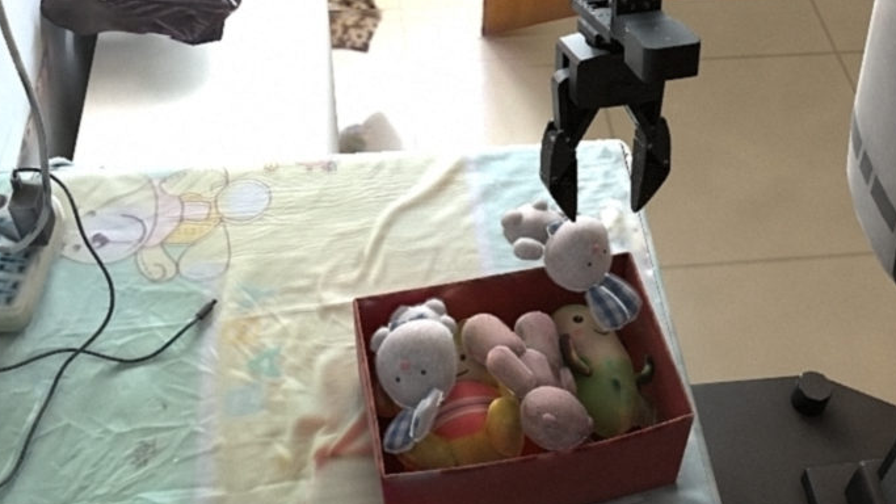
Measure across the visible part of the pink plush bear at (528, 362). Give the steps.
Physical size ~ 14.4 cm
Opposite edges: (495, 316), (584, 439)
Size in pixels = sqrt((584 - 495)**2 + (439 - 316)**2) = 152 px
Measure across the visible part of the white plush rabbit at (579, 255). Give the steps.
Physical size ~ 15.8 cm
Opposite edges: (516, 204), (641, 306)
Size in pixels = sqrt((641 - 516)**2 + (306 - 204)**2) = 161 px
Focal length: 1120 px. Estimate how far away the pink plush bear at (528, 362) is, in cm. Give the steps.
Depth = focal length * physical size / size in pixels = 1120 * 14.4 / 152 = 106.1 cm
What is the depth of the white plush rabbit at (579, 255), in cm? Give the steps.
Depth = focal length * physical size / size in pixels = 1120 * 15.8 / 161 = 109.9 cm
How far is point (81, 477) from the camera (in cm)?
106.9
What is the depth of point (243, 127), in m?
1.65
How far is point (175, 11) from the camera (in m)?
1.66
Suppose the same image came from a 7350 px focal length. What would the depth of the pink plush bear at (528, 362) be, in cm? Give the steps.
Depth = focal length * physical size / size in pixels = 7350 * 14.4 / 152 = 696.3 cm
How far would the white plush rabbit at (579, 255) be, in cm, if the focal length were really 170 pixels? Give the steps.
Depth = focal length * physical size / size in pixels = 170 * 15.8 / 161 = 16.7 cm
